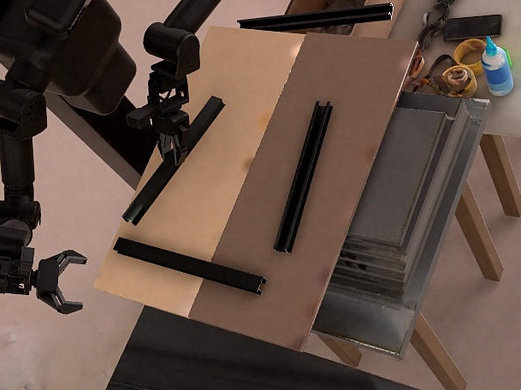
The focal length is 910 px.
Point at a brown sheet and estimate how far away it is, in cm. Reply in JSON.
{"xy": [364, 96], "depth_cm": 221.6}
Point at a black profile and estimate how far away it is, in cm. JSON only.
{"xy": [348, 15], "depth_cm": 240.4}
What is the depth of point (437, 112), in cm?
212.8
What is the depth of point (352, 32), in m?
2.379
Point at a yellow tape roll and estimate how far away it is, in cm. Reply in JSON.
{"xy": [474, 42], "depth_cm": 238.0}
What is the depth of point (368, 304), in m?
2.141
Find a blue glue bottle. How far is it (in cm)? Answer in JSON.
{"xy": [500, 68], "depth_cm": 222.2}
